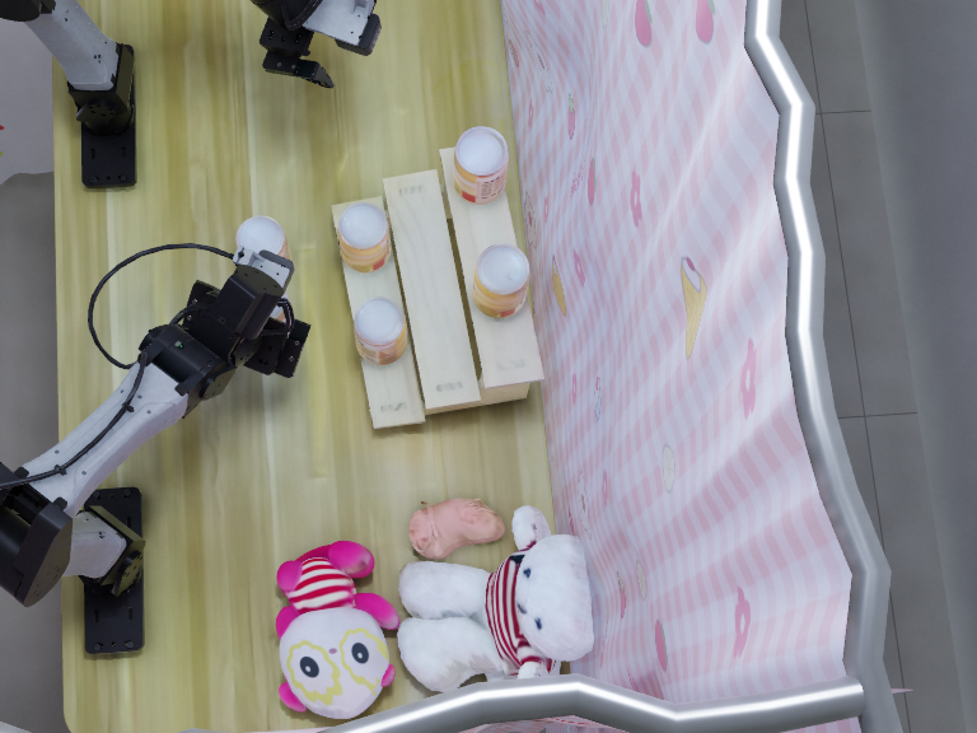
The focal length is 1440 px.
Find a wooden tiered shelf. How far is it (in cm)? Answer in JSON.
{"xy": [487, 227], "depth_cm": 173.4}
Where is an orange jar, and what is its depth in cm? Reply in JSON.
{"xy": [373, 323], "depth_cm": 173.0}
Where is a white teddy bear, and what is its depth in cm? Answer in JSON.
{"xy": [450, 625], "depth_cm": 172.9}
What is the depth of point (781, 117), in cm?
69.9
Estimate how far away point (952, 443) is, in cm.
248.4
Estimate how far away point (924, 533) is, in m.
2.586
